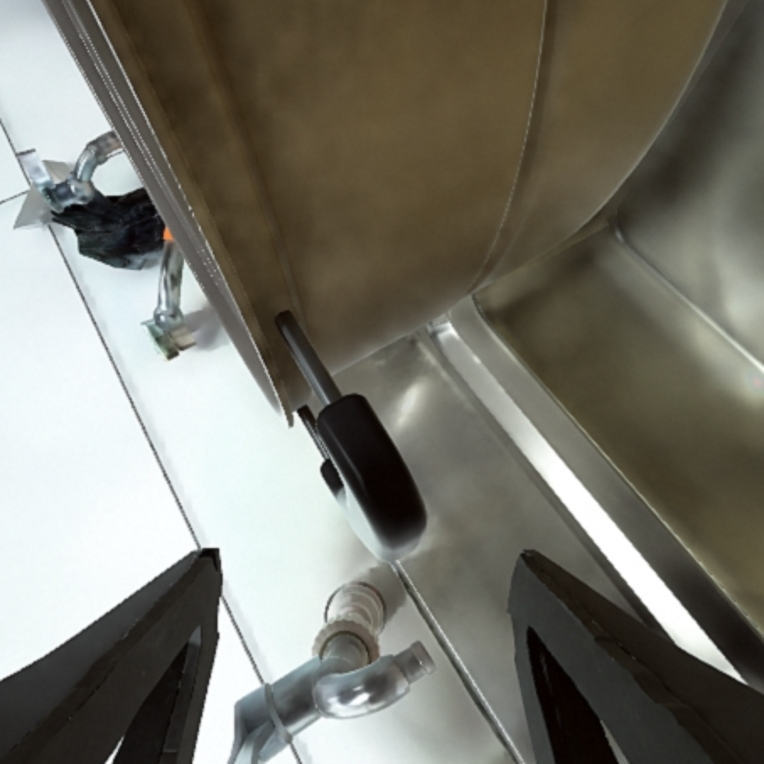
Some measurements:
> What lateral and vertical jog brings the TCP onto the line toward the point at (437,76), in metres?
0.012 meters to the right / 0.088 meters up.
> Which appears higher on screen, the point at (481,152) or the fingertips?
The point at (481,152).
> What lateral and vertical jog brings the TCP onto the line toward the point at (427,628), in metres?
0.055 meters to the right / 0.262 meters down.
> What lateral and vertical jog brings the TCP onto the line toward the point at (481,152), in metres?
0.024 meters to the right / 0.077 meters up.
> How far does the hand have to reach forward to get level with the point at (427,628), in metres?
~0.199 meters.
